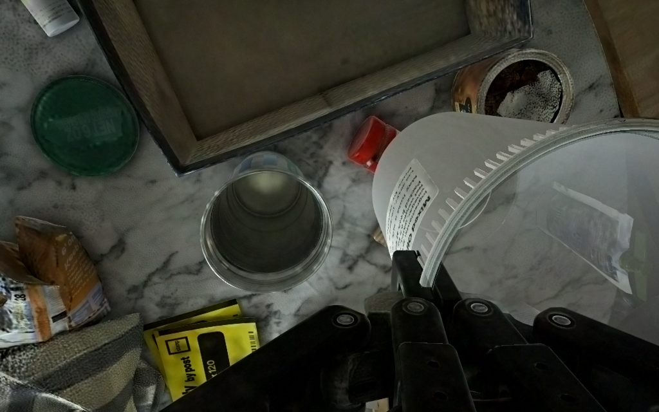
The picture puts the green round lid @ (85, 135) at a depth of 0.434 meters.
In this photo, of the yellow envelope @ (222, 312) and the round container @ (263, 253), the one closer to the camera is the round container.
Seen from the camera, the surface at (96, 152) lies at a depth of 0.439 meters.
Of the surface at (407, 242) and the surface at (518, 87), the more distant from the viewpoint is the surface at (518, 87).
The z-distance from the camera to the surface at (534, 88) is 0.450 meters.
